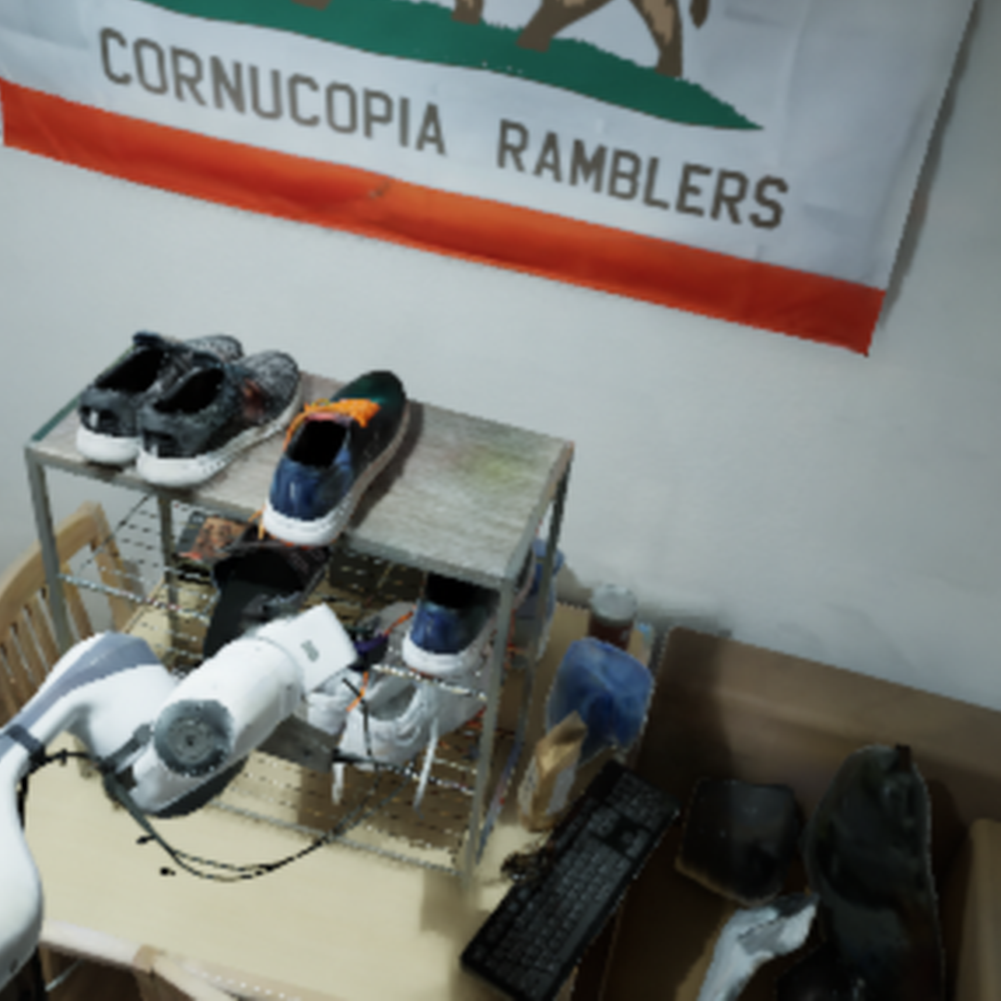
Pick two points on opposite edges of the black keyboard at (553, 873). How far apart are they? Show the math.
Physical span ≈ 16.6 cm
Edges: (518, 850), (612, 912)
Span in pixels = √((612 − 518)² + (912 − 850)²) = 113 px
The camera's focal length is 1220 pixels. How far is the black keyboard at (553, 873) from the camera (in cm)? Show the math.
Depth = focal length × physical span / span in pixels = 1220 × 16.6 / 113 = 179.2 cm
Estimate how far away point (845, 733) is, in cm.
210.6
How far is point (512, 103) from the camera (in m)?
1.765
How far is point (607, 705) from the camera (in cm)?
202.8
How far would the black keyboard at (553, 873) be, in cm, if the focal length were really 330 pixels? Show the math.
Depth = focal length × physical span / span in pixels = 330 × 16.6 / 113 = 48.5 cm
